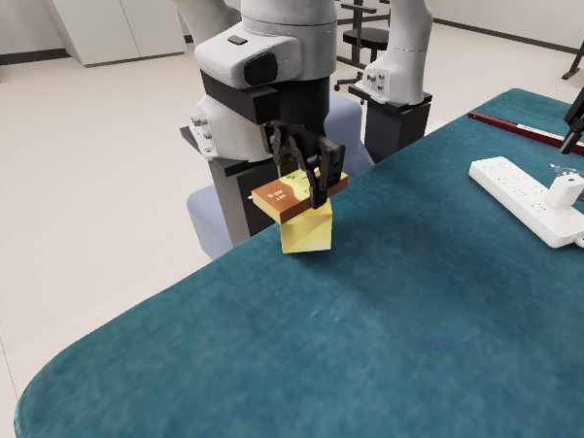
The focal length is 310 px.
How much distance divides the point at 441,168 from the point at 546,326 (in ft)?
1.21

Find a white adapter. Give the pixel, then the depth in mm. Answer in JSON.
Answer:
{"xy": [562, 188], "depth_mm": 409}

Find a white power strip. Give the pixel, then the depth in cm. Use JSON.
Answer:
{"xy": [519, 184], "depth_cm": 49.0}

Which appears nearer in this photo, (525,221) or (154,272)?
(525,221)

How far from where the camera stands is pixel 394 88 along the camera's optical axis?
80.3 cm

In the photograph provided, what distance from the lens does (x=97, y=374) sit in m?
0.38

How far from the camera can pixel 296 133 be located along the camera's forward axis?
14.11 inches

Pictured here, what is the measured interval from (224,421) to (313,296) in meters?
0.15

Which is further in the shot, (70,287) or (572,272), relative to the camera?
(70,287)

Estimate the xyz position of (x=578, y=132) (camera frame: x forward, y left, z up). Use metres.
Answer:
(0.387, -0.466, 0.141)

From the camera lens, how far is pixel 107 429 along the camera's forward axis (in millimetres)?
340

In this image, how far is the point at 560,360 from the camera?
0.29 m

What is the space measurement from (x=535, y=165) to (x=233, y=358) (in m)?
0.70

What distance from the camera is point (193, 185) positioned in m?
1.80

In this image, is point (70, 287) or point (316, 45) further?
point (70, 287)

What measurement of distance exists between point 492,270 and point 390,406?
24.5 centimetres

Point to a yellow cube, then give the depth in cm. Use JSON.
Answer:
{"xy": [318, 226], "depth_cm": 43.1}

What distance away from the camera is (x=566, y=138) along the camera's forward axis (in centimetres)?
40.1

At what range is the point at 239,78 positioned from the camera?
26.8 centimetres

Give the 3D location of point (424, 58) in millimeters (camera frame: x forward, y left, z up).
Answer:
(759, -376, 443)
